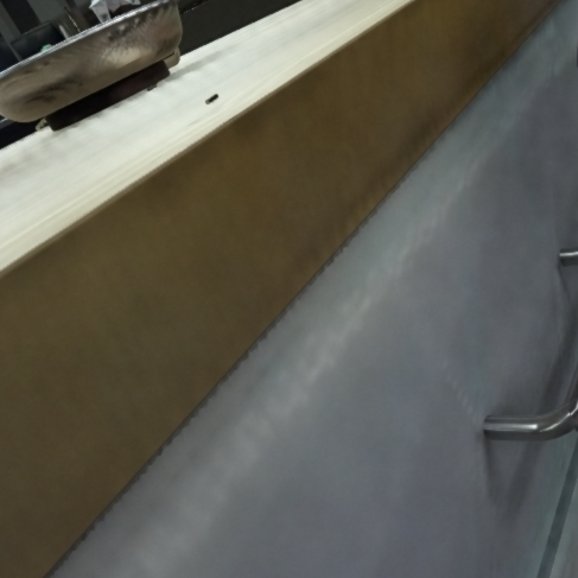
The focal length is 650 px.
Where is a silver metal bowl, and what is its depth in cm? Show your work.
Pixel: (57, 82)
Edge pixels: (0, 115), (182, 28)
Size in the image = √((182 − 0)² + (115 − 28)²) = 202 px
True size ≈ 12.5 cm
Depth = focal length × true size / size in the image = 650 × 12.5 / 202 = 40.2 cm
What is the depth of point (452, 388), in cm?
19.1
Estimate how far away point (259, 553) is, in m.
0.12
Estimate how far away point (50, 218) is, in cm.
10.7
